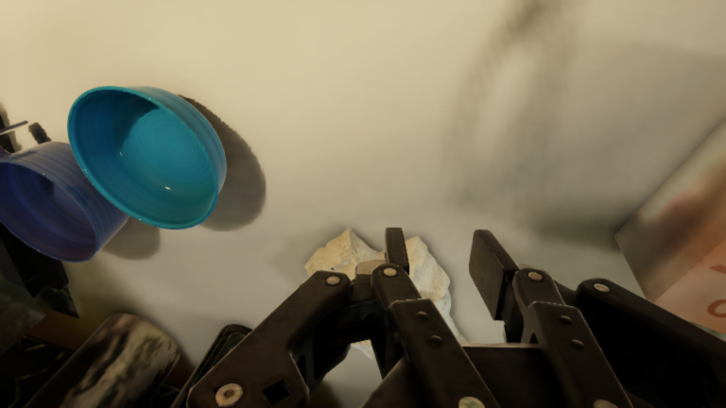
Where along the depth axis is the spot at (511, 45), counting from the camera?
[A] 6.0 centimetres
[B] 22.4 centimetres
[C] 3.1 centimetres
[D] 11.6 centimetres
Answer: [B] 22.4 centimetres
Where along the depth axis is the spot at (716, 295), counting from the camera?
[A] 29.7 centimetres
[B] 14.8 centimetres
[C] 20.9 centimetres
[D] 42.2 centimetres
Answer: [C] 20.9 centimetres
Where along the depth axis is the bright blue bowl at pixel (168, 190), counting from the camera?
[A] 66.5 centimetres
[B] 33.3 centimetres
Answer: [B] 33.3 centimetres
